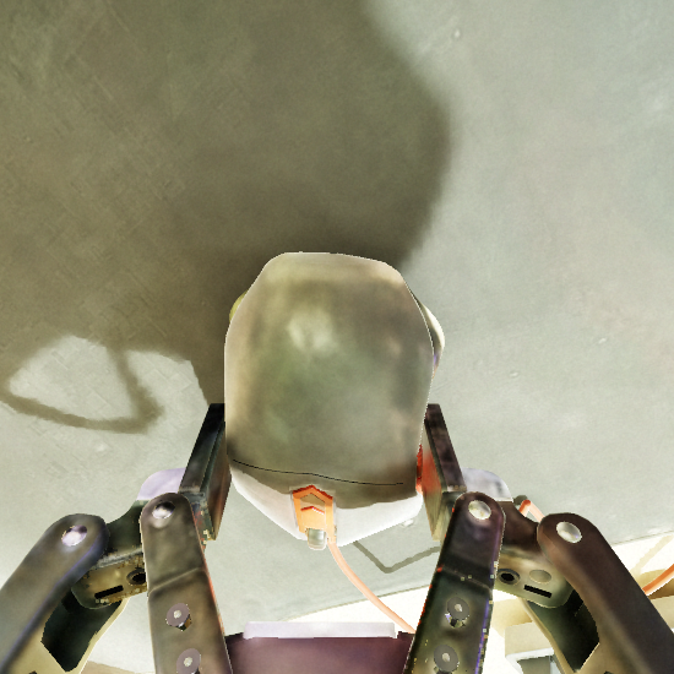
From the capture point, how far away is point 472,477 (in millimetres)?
116

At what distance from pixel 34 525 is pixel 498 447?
261 millimetres

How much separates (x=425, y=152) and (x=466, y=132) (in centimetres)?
1.2

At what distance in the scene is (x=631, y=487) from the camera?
0.183 m

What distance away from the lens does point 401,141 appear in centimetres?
12.6

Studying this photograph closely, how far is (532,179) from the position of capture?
0.126m

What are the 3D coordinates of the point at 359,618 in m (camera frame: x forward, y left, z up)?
(0.284, -0.015, -0.192)

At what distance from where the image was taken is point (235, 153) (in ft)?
0.442

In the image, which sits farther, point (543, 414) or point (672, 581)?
point (672, 581)

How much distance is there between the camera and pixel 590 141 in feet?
0.391

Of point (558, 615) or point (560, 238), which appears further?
point (560, 238)

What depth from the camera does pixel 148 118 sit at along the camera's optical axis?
0.133 metres

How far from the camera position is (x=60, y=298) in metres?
0.175

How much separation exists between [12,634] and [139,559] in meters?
0.025

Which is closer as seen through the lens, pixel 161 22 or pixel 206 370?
pixel 161 22

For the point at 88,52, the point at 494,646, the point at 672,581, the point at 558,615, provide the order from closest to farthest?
the point at 558,615
the point at 88,52
the point at 672,581
the point at 494,646

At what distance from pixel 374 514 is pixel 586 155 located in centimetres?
12.2

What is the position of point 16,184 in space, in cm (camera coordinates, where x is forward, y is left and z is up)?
(15.1, 11.5, 5.4)

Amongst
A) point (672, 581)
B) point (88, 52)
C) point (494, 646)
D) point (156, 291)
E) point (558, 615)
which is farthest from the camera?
point (494, 646)

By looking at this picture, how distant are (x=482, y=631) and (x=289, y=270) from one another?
0.088 m

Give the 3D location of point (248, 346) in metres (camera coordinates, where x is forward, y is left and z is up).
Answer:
(0.114, 0.024, -0.003)

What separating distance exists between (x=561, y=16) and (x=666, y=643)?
0.454 feet

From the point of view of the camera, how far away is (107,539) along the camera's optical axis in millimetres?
97
